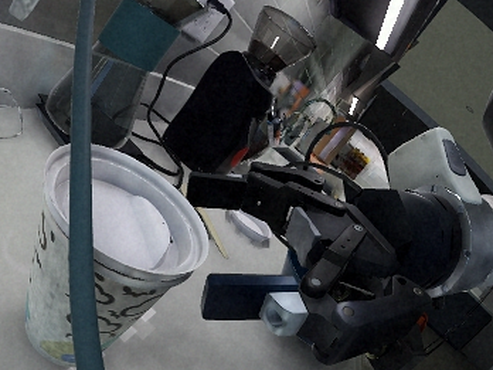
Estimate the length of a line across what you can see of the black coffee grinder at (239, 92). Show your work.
Real span ~ 14.3 cm
Opposite edges: (207, 68), (267, 113)
Span in the image = sqrt((267 - 207)**2 + (113 - 68)**2) = 75 px
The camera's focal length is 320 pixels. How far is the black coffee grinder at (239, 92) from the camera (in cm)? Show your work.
Distance = focal length * real span / span in the image = 320 * 14.3 / 75 = 61.0 cm
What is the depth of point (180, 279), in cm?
13.9
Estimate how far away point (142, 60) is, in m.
0.34
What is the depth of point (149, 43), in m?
0.33
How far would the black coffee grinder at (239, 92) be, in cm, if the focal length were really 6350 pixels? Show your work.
Distance = focal length * real span / span in the image = 6350 * 14.3 / 75 = 1210.7 cm
